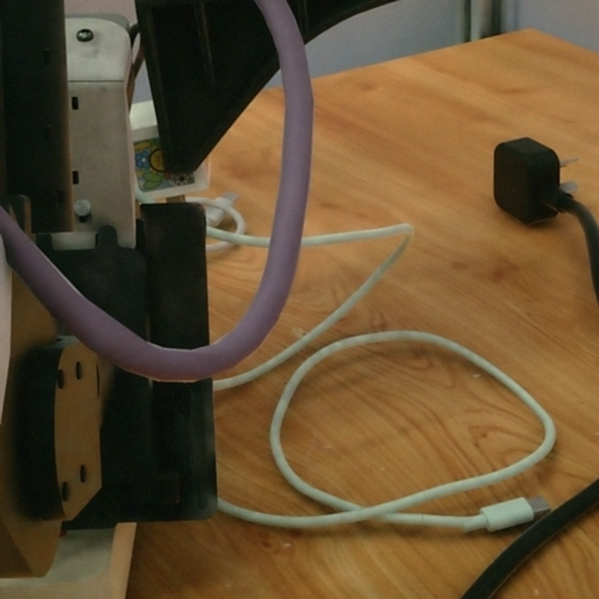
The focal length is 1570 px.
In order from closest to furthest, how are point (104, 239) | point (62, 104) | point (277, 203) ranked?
point (277, 203), point (62, 104), point (104, 239)

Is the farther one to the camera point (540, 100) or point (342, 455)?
point (540, 100)

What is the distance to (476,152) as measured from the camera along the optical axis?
852 millimetres

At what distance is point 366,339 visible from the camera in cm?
64.2

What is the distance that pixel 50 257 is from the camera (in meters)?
0.47

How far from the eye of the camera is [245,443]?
59.5cm

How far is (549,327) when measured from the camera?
66.9 cm

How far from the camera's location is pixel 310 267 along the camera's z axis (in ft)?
2.40

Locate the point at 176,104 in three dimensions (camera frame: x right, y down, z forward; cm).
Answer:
(-4.8, -7.6, 61.1)

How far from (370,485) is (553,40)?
0.53 m

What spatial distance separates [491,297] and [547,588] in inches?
8.27

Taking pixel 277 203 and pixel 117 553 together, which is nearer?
pixel 277 203

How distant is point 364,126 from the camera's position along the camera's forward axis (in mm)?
895

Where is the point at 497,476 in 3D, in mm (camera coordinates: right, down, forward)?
(69, 61, 545)

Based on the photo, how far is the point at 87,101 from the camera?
456 millimetres

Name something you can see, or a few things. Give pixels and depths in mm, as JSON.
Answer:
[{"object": "thick black cable", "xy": [501, 566], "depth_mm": 506}, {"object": "black plug", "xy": [535, 193], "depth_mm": 748}]

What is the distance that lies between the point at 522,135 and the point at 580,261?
0.542ft

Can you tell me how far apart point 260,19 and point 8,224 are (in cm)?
32.1
